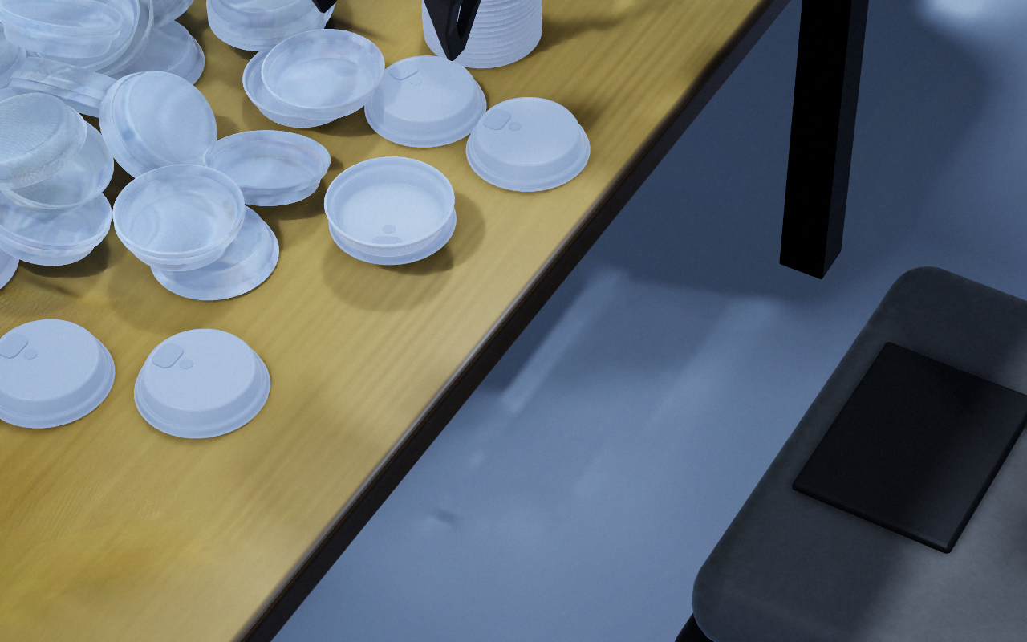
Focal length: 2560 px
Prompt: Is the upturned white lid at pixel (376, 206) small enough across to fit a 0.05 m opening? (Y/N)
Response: N

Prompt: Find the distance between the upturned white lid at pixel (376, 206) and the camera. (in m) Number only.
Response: 1.68

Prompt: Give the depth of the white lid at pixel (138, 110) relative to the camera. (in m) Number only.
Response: 1.69

